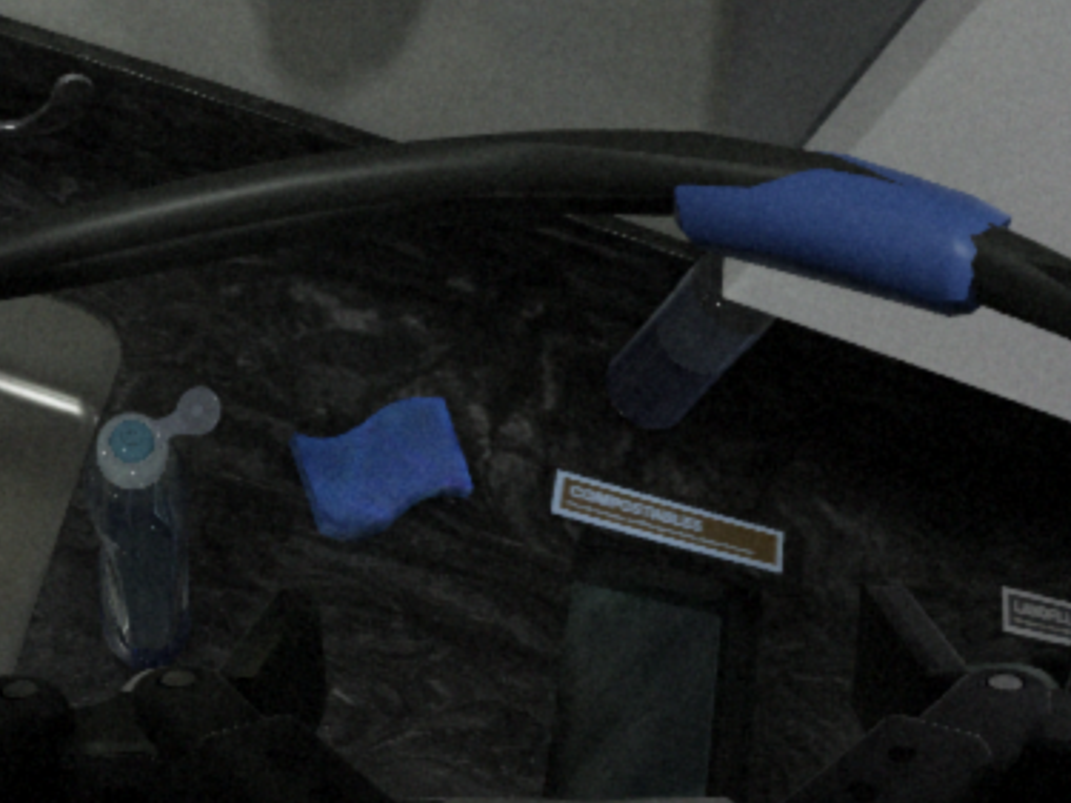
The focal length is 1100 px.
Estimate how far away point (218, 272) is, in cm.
74.8
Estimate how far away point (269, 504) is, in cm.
68.2
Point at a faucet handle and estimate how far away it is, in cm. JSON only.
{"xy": [81, 90], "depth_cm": 66.2}
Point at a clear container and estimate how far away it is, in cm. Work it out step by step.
Position in the image: (686, 350)
Edges: (651, 316), (716, 379)
Span in pixels = sqrt((716 - 651)^2 + (379 - 316)^2) = 91 px
Actual span: about 6.2 cm
Depth = focal length * actual span / span in pixels = 1100 * 6.2 / 91 = 74.9 cm
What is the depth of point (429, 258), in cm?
81.4
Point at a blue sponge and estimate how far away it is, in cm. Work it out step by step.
Position in the image: (341, 472)
Edges: (305, 493), (459, 442)
Span in pixels = sqrt((459 - 305)^2 + (493 - 442)^2) = 162 px
Actual span: about 10.9 cm
Depth = focal length * actual span / span in pixels = 1100 * 10.9 / 162 = 74.0 cm
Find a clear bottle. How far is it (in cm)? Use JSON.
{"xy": [138, 612], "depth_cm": 49.4}
